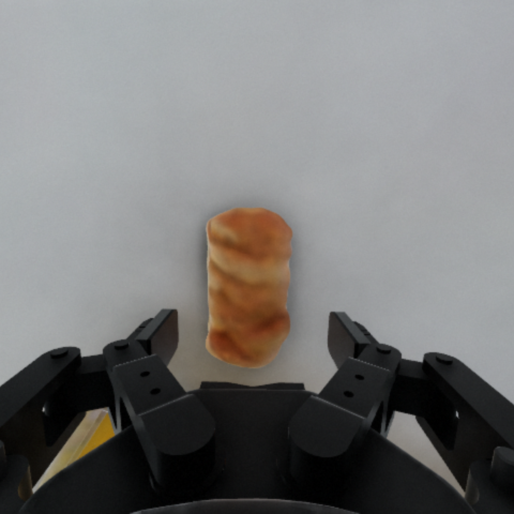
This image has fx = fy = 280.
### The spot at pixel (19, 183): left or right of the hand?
left

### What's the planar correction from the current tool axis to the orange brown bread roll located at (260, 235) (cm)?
0.4 to the right / 4.5 up

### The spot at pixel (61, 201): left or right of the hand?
left

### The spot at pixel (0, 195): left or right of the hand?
left

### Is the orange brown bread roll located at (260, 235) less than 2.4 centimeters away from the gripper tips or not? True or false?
false

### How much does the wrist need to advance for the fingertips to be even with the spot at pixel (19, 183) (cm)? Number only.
6.5

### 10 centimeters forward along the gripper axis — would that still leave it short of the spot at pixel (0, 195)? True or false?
false

